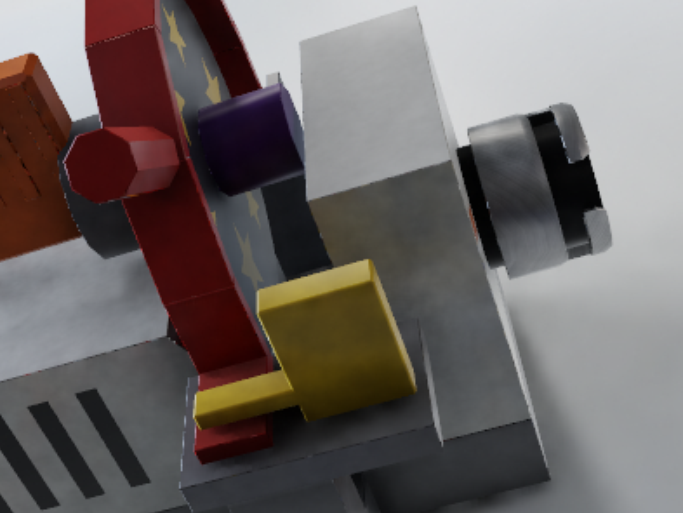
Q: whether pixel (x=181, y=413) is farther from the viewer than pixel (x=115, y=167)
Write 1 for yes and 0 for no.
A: 1
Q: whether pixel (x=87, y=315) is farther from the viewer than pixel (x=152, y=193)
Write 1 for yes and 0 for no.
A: 1
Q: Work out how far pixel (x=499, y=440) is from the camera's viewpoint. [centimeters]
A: About 39.2 centimetres.
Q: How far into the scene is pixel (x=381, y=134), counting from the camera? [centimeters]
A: About 34.8 centimetres.
